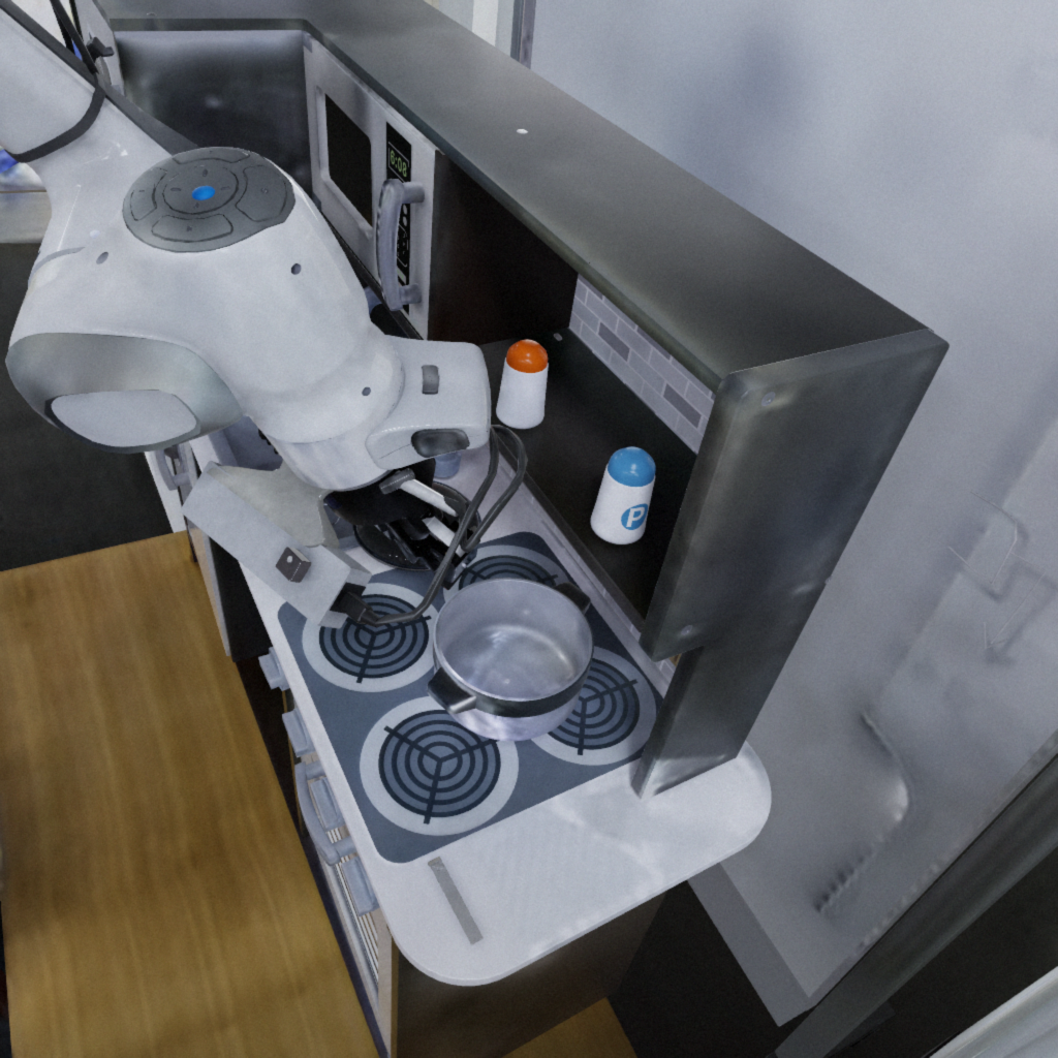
### Not the length, the width: how wide is the white shaker seen at (626, 507), in millimeters?
31

### Seen from the camera, which is farther off, the thin grey strip or the silver pot seen at (507, 642)?
silver pot

### To grasp the silver pot seen at (507, 642), what opening width is needed, in millimeters?
118

